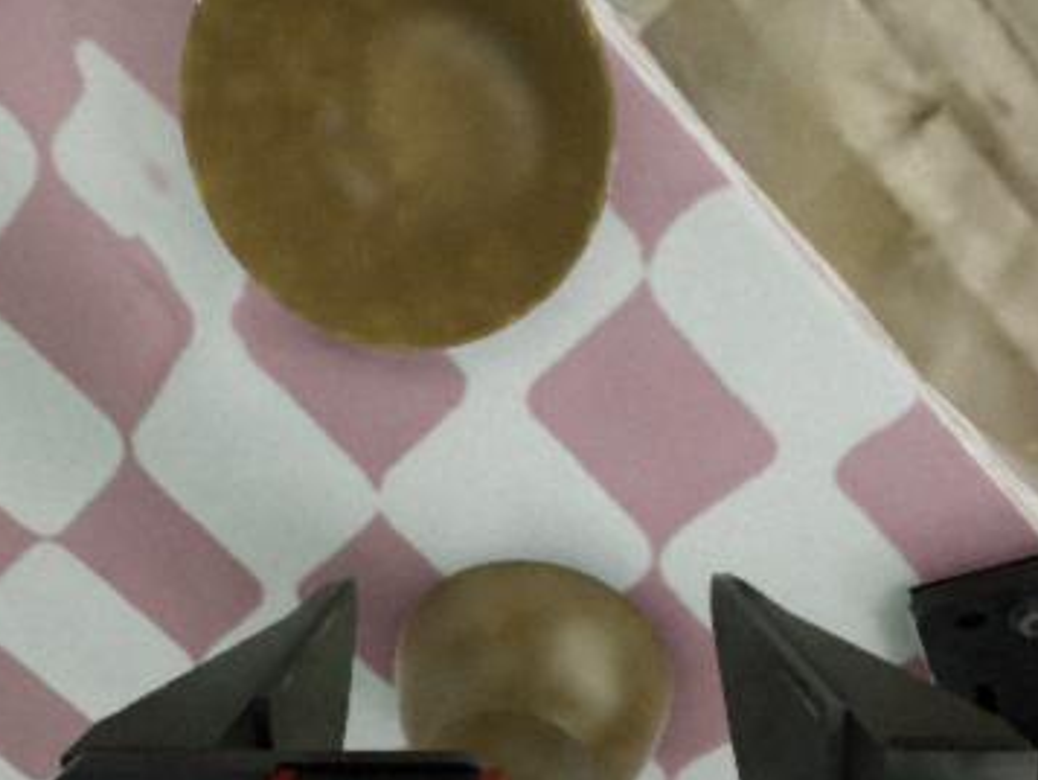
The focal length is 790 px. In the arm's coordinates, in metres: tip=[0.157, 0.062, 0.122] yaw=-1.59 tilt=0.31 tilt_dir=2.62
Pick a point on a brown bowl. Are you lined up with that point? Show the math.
Brown bowl: pixel (423, 97)
Going straight down, the gripper lands at: (574, 436)
Gap right in the picture: about -0.052 m
Gap up in the picture: about 0.117 m
Picture right, in the arm's axes = (cos(yaw), sin(yaw)) = (cos(-1.59), sin(-1.59)) = (-0.019, -1.000)
Picture up, in the arm's axes = (-sin(yaw), cos(yaw)) = (1.000, -0.019)
Move = gap right * picture right + gap up * picture up = -0.052 * (-0.019, -1.000) + 0.117 * (1.000, -0.019) = (0.118, 0.050) m
Goal = tip + move = (0.157, 0.062) + (0.118, 0.050) = (0.275, 0.112) m
Length of the move = sqrt(0.118^2 + 0.050^2) = 0.128 m
Lined up (within 0.02 m)? 0.128 >= 0.02, so no
